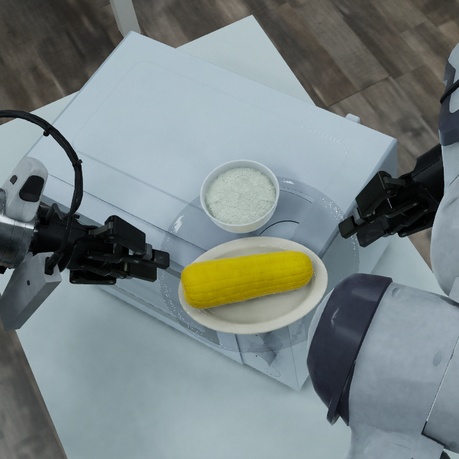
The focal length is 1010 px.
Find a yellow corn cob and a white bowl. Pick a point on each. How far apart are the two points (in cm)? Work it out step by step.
Yellow corn cob: pixel (283, 271), depth ≈ 120.3 cm
White bowl: pixel (241, 228), depth ≈ 124.3 cm
Gap across the image ≈ 7.2 cm
Depth gap = 124.3 − 120.3 = 4.0 cm
Total distance = √(gap across the image² + depth gap²) = √(7.2² + 4.0²) = 8.2 cm
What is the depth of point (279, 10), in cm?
288.6
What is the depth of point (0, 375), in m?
2.37
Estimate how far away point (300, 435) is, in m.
1.42
